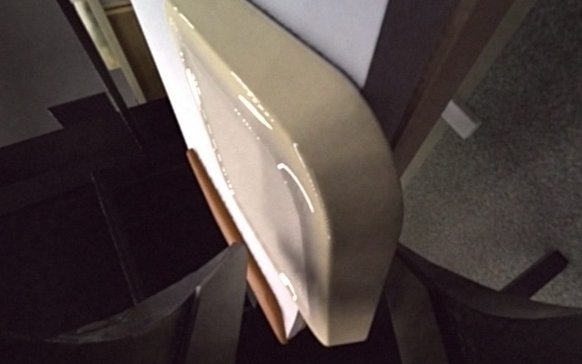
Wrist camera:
For the brown wooden slab @ (x=257, y=279) and the white rectangular tray @ (x=241, y=74), whose distance to the camera is larger? the brown wooden slab
What's the distance to the point at (x=422, y=312) from the camera position? roughly 87 mm
please estimate depth for the point at (x=316, y=171) roughly 73 mm
Depth comparison between the point at (x=36, y=320) and the point at (x=170, y=164): which is farther? the point at (x=170, y=164)
Would you say the point at (x=484, y=296) is behind the point at (x=15, y=239), depth-wise, from the camera's view? Answer yes or no. no
I need to know if the point at (x=328, y=239) is closer than 100 mm to the camera. Answer yes or no. yes
how far apart the brown wooden slab @ (x=257, y=279) and the white rectangular tray @ (x=241, y=74) roughly 425 mm
